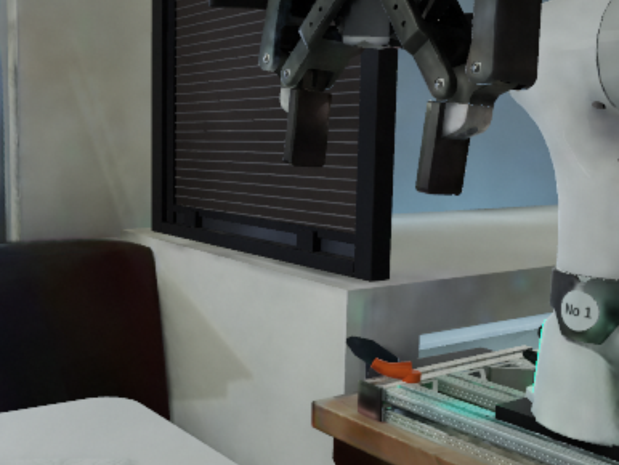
### How far away does pixel <396, 292> sit from the point where this was shot? In centimetres, please.
118 centimetres

### Pixel <549, 271> is it farther from camera than pixel <151, 161>? Yes or no?
no

### closest to cam between pixel <117, 50> and pixel <377, 332>?
pixel <377, 332>

### What's the distance to pixel <212, 90> from the camera position? In centimetres, please.
151 centimetres

### So is pixel <183, 48> further from the camera than 300 centimetres, would you say? Yes or no?
no

### how far away is pixel <549, 271> from pixel <396, 292>
In centimetres, please.
33 centimetres

